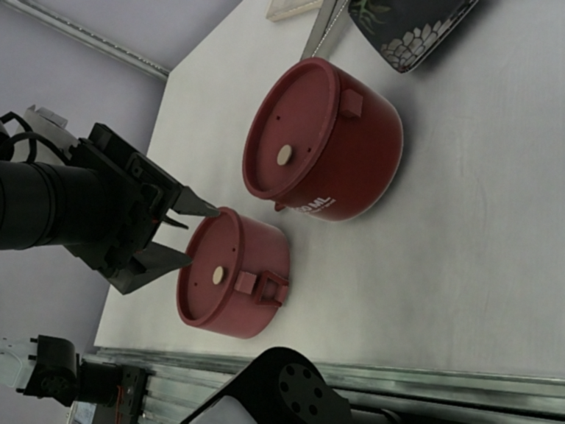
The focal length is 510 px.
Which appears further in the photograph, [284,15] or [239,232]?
[284,15]

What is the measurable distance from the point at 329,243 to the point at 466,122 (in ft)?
0.610

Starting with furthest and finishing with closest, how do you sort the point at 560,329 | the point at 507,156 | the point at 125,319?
the point at 125,319 → the point at 507,156 → the point at 560,329

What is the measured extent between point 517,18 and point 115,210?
0.370 meters

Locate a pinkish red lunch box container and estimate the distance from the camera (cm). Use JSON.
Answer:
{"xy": [255, 285], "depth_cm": 56.1}

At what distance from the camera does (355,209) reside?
1.610 feet

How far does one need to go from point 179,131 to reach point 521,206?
85.3cm

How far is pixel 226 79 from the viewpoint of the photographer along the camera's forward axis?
3.182 feet

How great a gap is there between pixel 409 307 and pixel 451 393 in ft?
0.248

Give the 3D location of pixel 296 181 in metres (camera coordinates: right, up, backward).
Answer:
(0.012, 0.027, -0.446)

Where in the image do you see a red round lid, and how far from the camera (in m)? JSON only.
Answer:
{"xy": [288, 147], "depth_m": 0.484}

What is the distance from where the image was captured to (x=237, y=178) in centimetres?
78.5

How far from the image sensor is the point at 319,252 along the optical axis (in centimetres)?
55.4

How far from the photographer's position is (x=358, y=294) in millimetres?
483

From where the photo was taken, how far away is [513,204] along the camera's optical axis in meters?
0.380

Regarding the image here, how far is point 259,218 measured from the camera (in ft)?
2.261

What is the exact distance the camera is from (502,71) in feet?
1.413

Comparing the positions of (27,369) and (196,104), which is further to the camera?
(196,104)

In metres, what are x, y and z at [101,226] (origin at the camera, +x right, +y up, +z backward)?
(-0.132, -0.010, -0.370)
